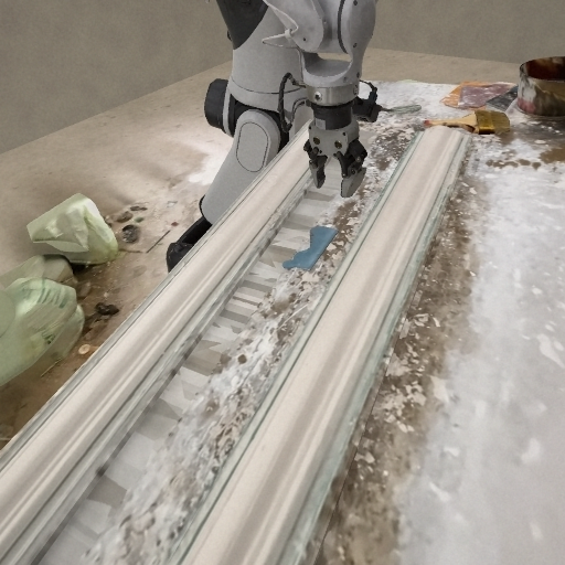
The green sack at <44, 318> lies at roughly 1.55m from the camera.
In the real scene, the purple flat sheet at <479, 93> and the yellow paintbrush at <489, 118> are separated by 0.18m, point to point.
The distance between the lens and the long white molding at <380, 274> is 0.59m.
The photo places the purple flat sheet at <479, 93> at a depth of 1.06m.
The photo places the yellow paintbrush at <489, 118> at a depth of 0.93m.
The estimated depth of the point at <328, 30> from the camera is 0.49m.
